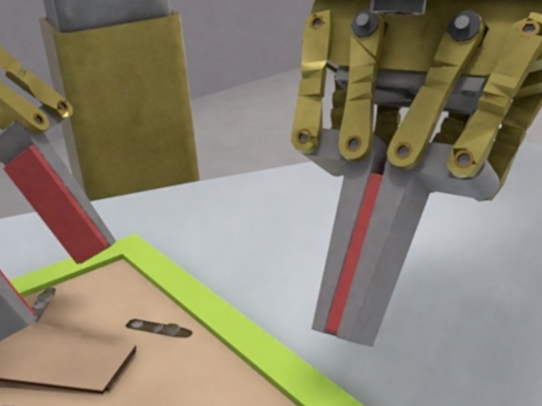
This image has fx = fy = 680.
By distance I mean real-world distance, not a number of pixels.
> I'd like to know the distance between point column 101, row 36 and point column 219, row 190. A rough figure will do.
29 cm
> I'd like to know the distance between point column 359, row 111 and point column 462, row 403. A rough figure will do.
15 cm
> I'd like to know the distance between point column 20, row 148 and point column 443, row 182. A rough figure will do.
18 cm
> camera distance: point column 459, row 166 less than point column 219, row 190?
Yep
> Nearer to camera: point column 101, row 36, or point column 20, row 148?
Point column 20, row 148
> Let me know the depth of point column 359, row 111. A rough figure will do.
24 cm
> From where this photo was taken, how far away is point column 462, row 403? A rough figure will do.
30 cm
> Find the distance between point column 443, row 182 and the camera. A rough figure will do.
23 cm
